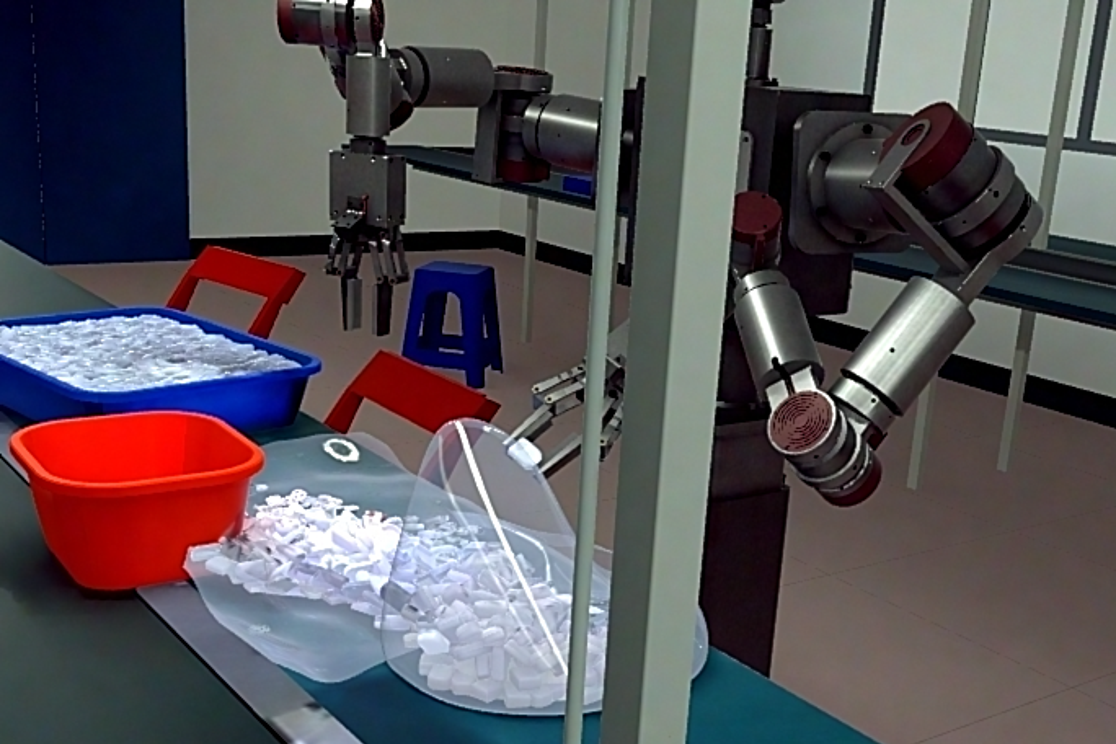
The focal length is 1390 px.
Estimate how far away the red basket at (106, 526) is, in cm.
147.4
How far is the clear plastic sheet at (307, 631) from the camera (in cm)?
134.8
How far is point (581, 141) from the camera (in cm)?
195.0
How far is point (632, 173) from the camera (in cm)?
187.1
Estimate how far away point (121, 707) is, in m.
1.213
